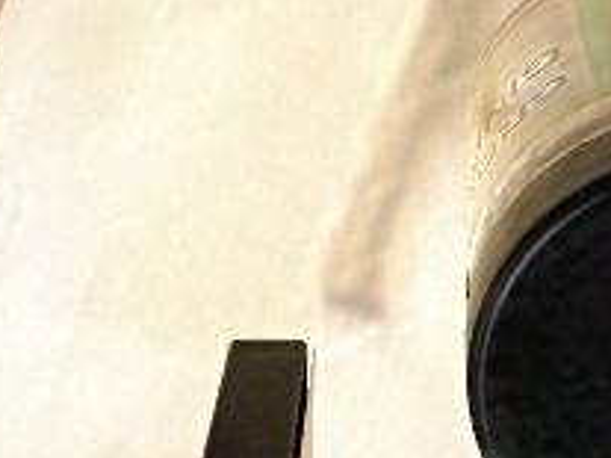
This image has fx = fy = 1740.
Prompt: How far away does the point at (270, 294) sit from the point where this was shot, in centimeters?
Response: about 28.5cm

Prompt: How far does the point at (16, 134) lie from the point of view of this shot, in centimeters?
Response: about 27.9cm

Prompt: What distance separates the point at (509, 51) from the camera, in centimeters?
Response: about 24.2cm

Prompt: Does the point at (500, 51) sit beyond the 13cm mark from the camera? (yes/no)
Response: yes

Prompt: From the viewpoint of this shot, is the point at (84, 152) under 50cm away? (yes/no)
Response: yes

